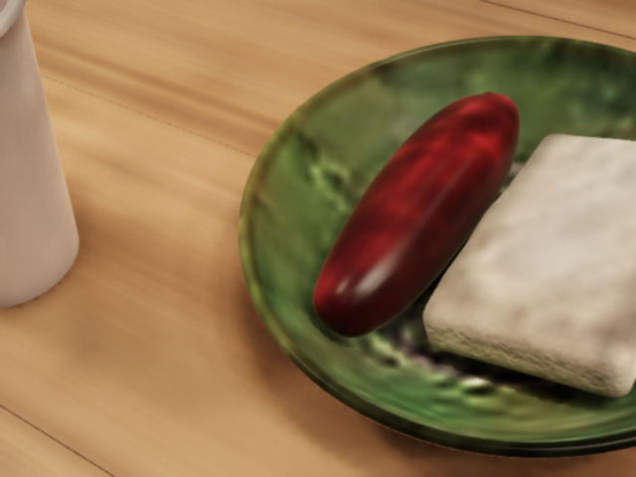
Work out how far pixel <607, 292> is from the camera's viewpoint. A rough figure will do. Answer: approximately 28 cm
How far does pixel <422, 114> lie from the point of view of this shot? A rough figure will do. Answer: approximately 39 cm
Pixel <62, 203> or pixel <625, 437>, which one's closer? Answer: pixel <625, 437>
Can you tell if pixel <290, 135> is more than 20 cm away from the camera? Answer: yes
How far is pixel <181, 124> from me, looking through this camera? A rough figure will do. Answer: approximately 44 cm
distance camera pixel <403, 362>
A rough figure will do. Answer: approximately 32 cm
Give an estimate of the distance between pixel <422, 114> and pixel <62, 203>. A rough figure will do. Answer: approximately 16 cm
